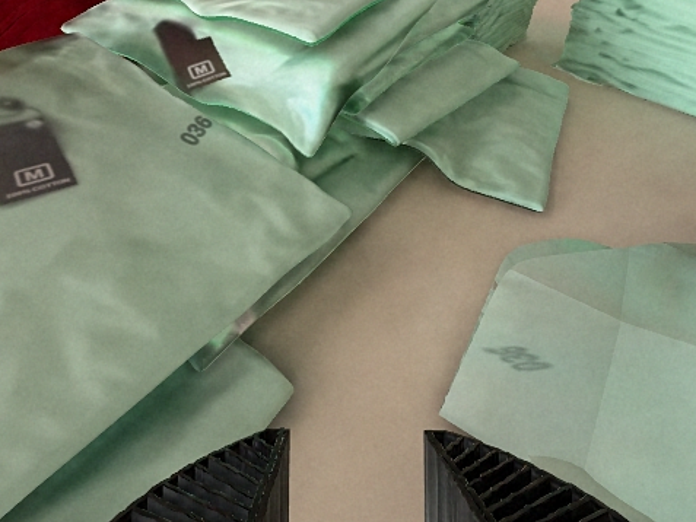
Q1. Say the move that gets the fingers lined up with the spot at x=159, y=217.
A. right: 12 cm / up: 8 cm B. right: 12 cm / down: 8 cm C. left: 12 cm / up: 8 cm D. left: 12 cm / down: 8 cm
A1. C.

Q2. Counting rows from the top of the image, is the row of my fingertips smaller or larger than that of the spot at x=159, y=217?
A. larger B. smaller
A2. A.

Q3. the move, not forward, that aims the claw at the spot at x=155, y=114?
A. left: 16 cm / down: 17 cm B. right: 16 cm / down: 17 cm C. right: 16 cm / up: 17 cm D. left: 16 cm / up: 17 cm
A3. D.

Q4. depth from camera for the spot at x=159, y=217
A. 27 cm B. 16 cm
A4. A.

